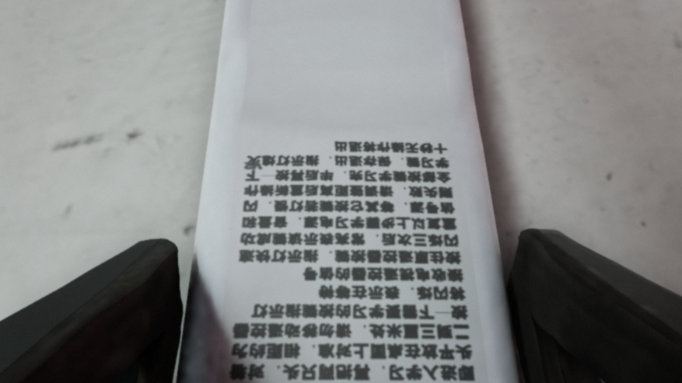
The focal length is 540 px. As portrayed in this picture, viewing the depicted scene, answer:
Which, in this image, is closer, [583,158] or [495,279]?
[495,279]

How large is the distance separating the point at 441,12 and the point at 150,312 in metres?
0.073

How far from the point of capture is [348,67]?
9.7cm

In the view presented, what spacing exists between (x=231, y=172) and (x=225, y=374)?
1.18 inches

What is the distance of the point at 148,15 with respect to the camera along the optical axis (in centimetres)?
13.1

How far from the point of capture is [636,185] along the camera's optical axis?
11.4 centimetres

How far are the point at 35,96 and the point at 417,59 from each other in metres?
0.085

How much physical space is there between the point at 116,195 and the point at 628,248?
10.3 centimetres

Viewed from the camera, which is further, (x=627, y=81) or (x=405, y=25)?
(x=627, y=81)

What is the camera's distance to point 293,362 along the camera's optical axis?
7.1 centimetres

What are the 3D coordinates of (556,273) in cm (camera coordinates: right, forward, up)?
(2.6, 6.6, -1.0)

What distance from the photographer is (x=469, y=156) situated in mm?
87

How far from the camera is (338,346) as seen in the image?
72 mm

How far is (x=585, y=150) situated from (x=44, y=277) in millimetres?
113

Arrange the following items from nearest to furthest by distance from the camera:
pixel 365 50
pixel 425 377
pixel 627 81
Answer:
pixel 425 377, pixel 365 50, pixel 627 81

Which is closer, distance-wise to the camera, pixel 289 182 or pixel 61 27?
pixel 289 182

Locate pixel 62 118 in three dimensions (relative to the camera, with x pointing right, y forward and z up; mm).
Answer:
(-61, 116, 16)

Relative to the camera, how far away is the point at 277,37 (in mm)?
97

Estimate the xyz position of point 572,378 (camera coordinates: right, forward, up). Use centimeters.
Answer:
(3.0, 7.2, -2.4)

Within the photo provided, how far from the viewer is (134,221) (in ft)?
0.347

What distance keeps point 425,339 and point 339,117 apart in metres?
0.039

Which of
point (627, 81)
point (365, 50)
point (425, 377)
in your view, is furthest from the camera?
point (627, 81)

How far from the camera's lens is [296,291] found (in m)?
0.075
